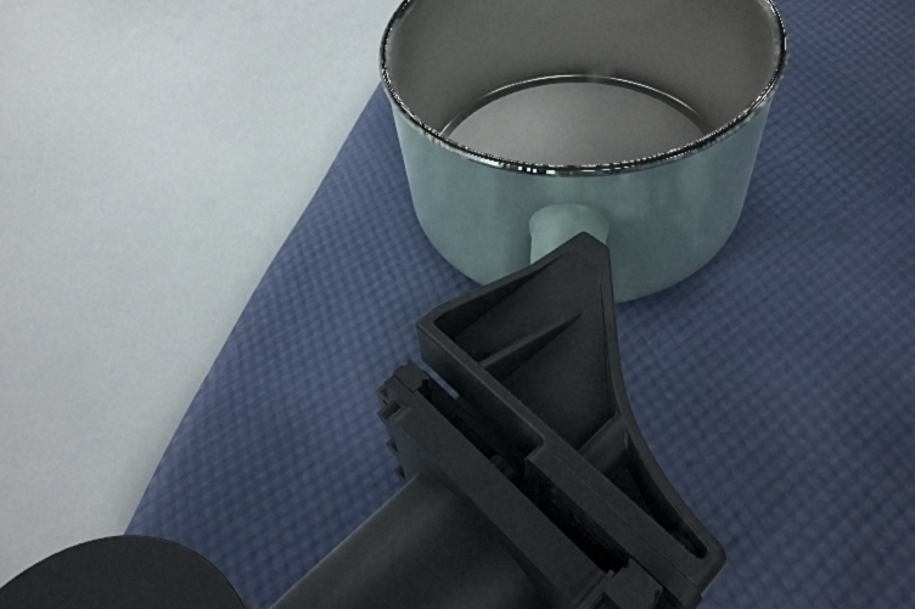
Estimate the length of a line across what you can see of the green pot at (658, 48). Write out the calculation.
Real span ≈ 15.1 cm
Edges: (382, 84), (761, 137)
Span in pixels = √((761 - 382)² + (137 - 84)²) = 383 px
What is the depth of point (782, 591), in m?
0.249
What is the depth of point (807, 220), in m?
0.346
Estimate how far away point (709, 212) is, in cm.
30.1
